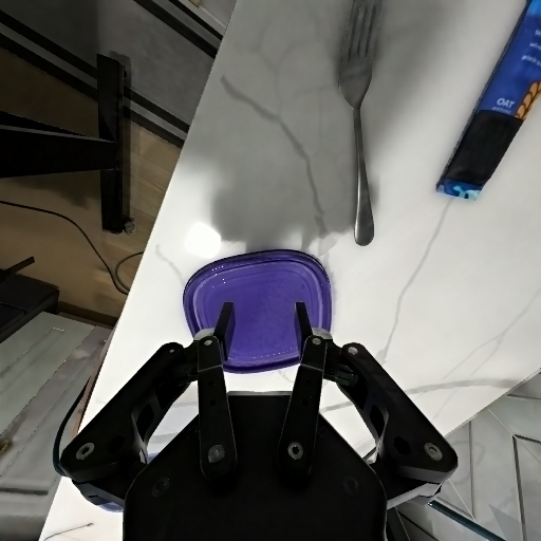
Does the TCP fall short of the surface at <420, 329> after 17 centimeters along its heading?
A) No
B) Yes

A

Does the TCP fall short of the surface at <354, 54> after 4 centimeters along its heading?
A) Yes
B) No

A

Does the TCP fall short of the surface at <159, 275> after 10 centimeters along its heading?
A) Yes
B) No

B

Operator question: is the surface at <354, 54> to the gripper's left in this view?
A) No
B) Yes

A

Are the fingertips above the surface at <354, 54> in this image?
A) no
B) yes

A

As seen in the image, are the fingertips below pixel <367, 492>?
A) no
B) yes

A

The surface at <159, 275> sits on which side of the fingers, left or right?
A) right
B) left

B

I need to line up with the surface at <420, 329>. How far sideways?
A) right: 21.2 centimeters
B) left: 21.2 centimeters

A

